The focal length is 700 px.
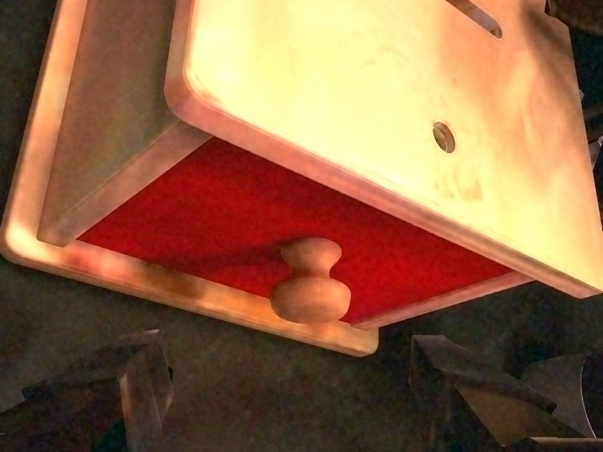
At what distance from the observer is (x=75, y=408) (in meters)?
0.113

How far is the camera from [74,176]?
192mm

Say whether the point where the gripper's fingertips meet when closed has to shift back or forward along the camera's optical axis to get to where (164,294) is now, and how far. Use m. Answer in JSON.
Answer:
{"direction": "forward", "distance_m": 0.069}

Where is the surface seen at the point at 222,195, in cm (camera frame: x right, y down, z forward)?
(-2.1, -0.8, 18.2)

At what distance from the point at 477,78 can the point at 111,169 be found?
0.343 ft

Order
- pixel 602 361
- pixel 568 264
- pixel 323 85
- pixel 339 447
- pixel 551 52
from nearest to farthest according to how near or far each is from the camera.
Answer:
pixel 323 85 < pixel 568 264 < pixel 551 52 < pixel 339 447 < pixel 602 361

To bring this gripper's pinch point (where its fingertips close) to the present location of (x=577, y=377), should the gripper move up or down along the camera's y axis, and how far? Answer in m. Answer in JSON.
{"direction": "down", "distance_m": 0.041}

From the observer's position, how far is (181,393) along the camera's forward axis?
0.229 metres

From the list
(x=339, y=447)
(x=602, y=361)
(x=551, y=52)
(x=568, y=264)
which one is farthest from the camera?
(x=602, y=361)

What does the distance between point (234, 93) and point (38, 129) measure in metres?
0.107

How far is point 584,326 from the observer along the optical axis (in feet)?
1.364

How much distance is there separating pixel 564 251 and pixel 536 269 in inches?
0.44

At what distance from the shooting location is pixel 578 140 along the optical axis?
22.9 cm

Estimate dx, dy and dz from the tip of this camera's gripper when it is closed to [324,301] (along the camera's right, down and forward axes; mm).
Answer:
(9, -10, 35)

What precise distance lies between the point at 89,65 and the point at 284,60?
0.093 metres

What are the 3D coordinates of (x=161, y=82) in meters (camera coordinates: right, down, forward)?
(-0.032, -0.033, 0.161)

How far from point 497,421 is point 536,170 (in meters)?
0.113

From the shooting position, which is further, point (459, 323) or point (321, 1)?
point (459, 323)

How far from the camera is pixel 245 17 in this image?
0.468 feet

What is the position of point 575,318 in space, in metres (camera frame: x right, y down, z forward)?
(0.161, 0.054, 0.411)

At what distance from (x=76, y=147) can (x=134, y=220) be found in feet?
0.088

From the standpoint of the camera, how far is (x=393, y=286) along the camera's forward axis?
0.773 feet

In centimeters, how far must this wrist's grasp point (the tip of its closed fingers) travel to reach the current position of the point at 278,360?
10.3

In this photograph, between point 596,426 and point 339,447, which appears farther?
point 596,426

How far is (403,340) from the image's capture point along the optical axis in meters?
0.307

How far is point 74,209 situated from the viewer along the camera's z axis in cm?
18.5

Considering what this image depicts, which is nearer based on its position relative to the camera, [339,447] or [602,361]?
[339,447]
